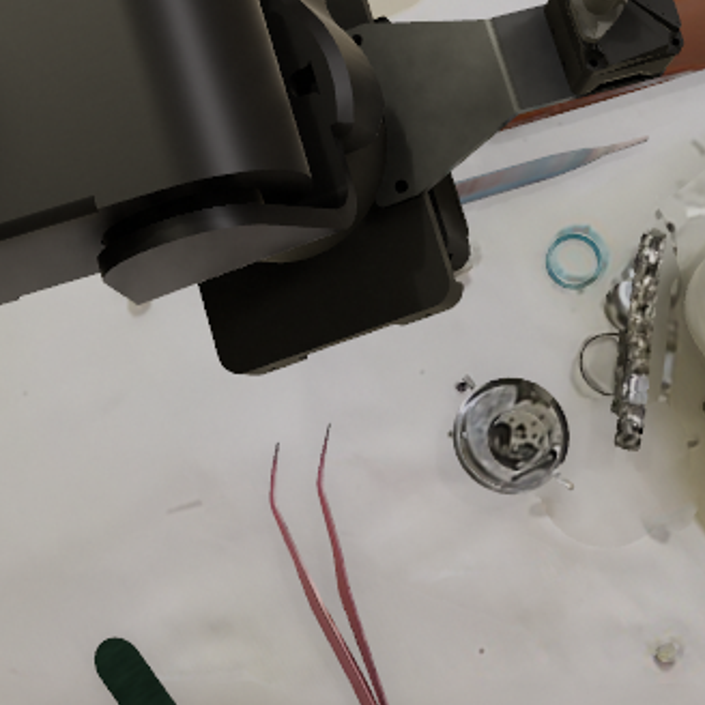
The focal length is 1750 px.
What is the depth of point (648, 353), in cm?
54.0
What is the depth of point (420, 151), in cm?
43.8
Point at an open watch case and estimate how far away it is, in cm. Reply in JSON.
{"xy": [493, 443], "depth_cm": 54.2}
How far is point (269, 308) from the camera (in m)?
0.451
